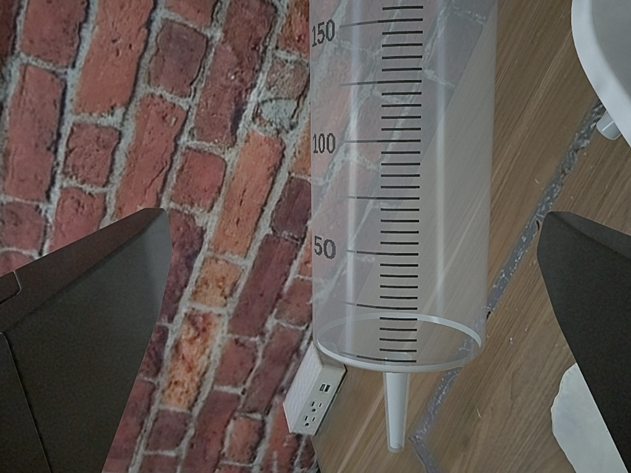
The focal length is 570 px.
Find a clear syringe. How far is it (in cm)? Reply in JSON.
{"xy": [368, 55], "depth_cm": 13.1}
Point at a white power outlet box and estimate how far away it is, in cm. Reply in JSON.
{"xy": [305, 412], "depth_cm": 90.1}
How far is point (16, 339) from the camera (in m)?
0.063
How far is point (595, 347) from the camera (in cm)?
9.3
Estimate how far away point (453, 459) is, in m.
0.620
